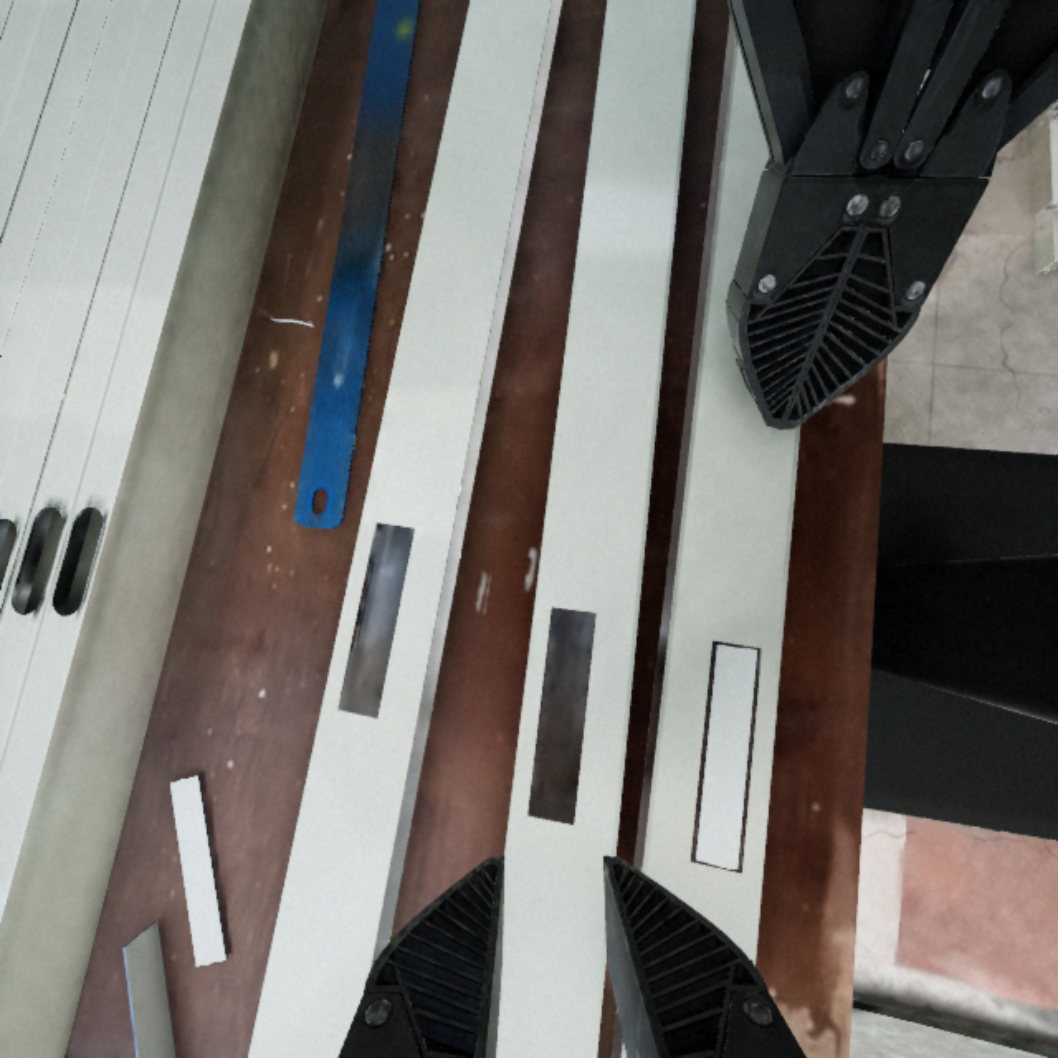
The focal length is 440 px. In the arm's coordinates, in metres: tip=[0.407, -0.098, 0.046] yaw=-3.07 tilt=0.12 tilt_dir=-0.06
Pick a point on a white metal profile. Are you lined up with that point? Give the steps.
White metal profile: pixel (496, 53)
Where the gripper would land: (561, 827)
Offset right in the image ~ -0.026 m
Offset up in the image ~ 0.337 m
Image right, in the arm's axes = (cos(yaw), sin(yaw)) = (cos(-3.07), sin(-3.07)) = (-0.997, -0.072)
Image up, in the arm's axes = (-sin(yaw), cos(yaw)) = (0.072, -0.997)
Move = offset right * image right + offset up * image up = -0.026 * (-0.997, -0.072) + 0.337 * (0.072, -0.997) = (0.050, -0.334) m
Target = tip + move = (0.407, -0.098) + (0.050, -0.334) = (0.457, -0.432) m
Distance to move = sqrt(0.050**2 + (-0.334)**2) = 0.338 m
Lined up (within 0.02 m)? 0.338 >= 0.02, so no
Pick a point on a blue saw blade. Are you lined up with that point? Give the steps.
Blue saw blade: pixel (338, 354)
Where the gripper would land: (561, 827)
Offset right in the image ~ -0.108 m
Offset up in the image ~ 0.201 m
Image right, in the arm's axes = (cos(yaw), sin(yaw)) = (cos(-3.07), sin(-3.07)) = (-0.997, -0.072)
Image up, in the arm's axes = (-sin(yaw), cos(yaw)) = (0.072, -0.997)
Move = offset right * image right + offset up * image up = -0.108 * (-0.997, -0.072) + 0.201 * (0.072, -0.997) = (0.122, -0.193) m
Target = tip + move = (0.407, -0.098) + (0.122, -0.193) = (0.529, -0.291) m
Distance to move = sqrt(0.122**2 + (-0.193)**2) = 0.228 m
Lined up (within 0.02 m)? 0.228 >= 0.02, so no
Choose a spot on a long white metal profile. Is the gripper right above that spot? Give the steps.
Long white metal profile: pixel (53, 781)
Where the gripper would land: (561, 827)
Offset right in the image ~ -0.195 m
Offset up in the image ~ 0.014 m
Image right, in the arm's axes = (cos(yaw), sin(yaw)) = (cos(-3.07), sin(-3.07)) = (-0.997, -0.072)
Image up, in the arm's axes = (-sin(yaw), cos(yaw)) = (0.072, -0.997)
Move = offset right * image right + offset up * image up = -0.195 * (-0.997, -0.072) + 0.014 * (0.072, -0.997) = (0.195, 0.000) m
Target = tip + move = (0.407, -0.098) + (0.195, 0.000) = (0.602, -0.098) m
Distance to move = sqrt(0.195**2 + 0.000**2) = 0.195 m
Lined up (within 0.02 m)? 0.195 >= 0.02, so no
